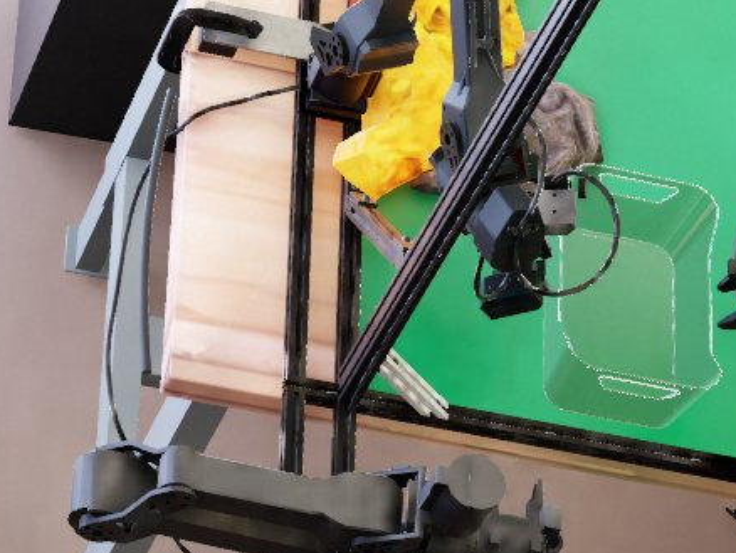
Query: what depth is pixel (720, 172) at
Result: approximately 4.29 m
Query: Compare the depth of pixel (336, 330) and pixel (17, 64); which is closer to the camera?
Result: pixel (336, 330)
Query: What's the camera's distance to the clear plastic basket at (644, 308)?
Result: approximately 4.15 m
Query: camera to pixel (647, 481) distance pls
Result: approximately 4.09 m
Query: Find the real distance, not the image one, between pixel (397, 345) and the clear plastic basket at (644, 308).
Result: approximately 0.29 m
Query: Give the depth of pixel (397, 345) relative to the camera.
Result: approximately 4.04 m
